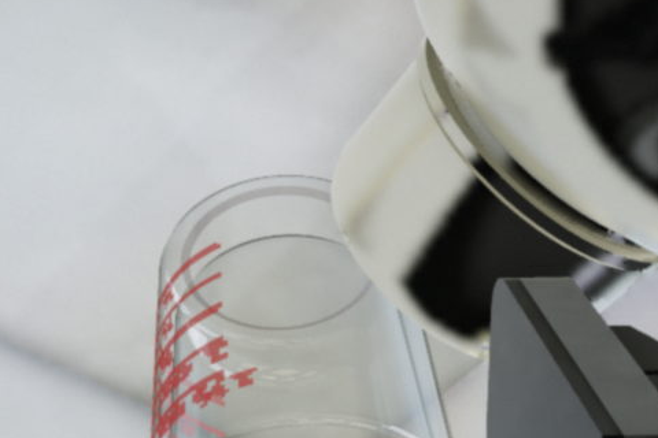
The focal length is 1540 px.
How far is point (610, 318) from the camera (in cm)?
25.3
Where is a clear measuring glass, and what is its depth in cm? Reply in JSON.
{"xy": [315, 426], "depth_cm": 25.0}
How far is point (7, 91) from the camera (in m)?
0.235
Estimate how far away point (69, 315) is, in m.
0.265
